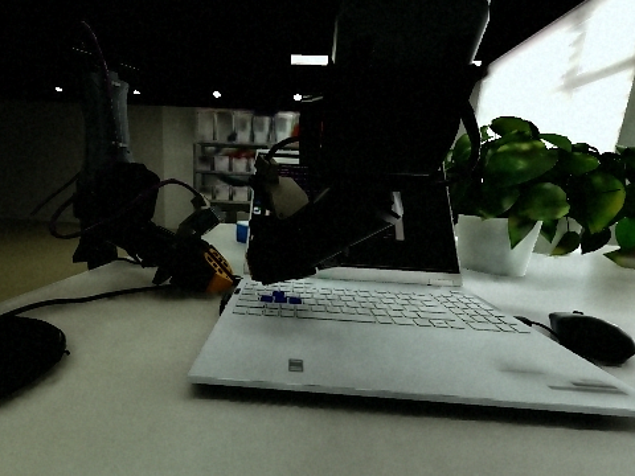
Between the computer mouse at column 599, row 347 and the spot at pixel column 261, row 323, the one closer to the camera is the spot at pixel column 261, row 323.
Along the camera's viewing axis, the spot at pixel column 454, row 65 is 4.9 inches out.
Given the spot at pixel column 490, row 152 and the spot at pixel column 422, row 357, the farther one from the lens is the spot at pixel column 490, row 152.
From the camera's viewpoint, the farther of the green plant at column 515, row 161 and the spot at pixel column 349, row 366 is the green plant at column 515, row 161.
Between the spot at pixel column 368, row 9 and the spot at pixel column 568, row 161, the one closer to the camera is the spot at pixel column 368, row 9.
The green plant at column 515, row 161 lies at a distance from the computer mouse at column 599, row 347 of about 13.5 inches.
Measured point to point, the spot at pixel column 422, row 357 and the spot at pixel column 261, row 323 are 6.2 inches apart.
